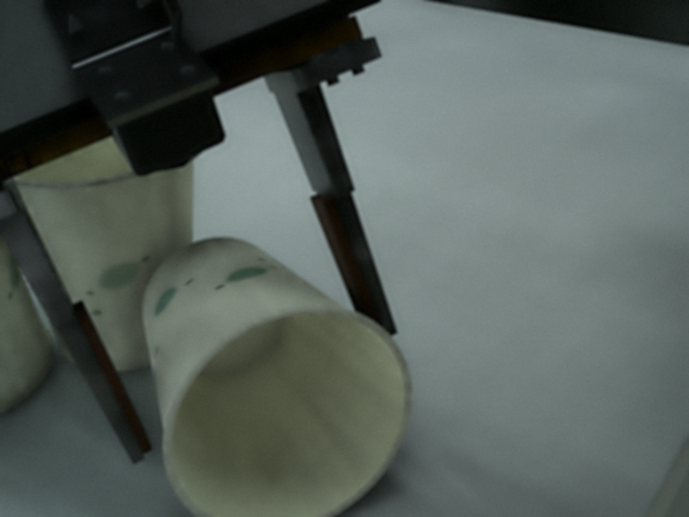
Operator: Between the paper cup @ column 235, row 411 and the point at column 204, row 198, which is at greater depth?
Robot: The point at column 204, row 198.
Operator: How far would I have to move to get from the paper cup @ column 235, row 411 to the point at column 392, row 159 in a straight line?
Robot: 20.3 cm.
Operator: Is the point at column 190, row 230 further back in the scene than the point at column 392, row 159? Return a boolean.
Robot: False
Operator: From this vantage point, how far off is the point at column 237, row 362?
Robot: 34.5 cm.
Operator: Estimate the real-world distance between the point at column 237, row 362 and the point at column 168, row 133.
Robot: 14.0 cm.
